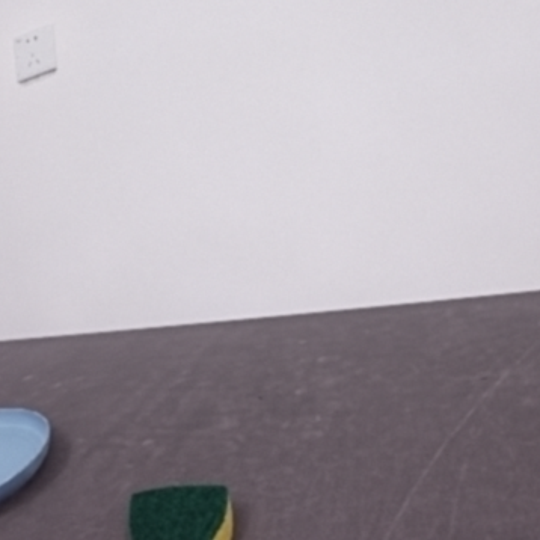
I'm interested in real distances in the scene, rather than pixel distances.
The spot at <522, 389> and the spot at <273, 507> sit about 25.4 cm from each other.
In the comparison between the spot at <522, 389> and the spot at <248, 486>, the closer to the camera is the spot at <248, 486>.
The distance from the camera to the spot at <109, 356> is 69.0 cm.
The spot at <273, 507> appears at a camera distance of 31.3 cm.
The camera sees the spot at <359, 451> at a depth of 36.5 cm.
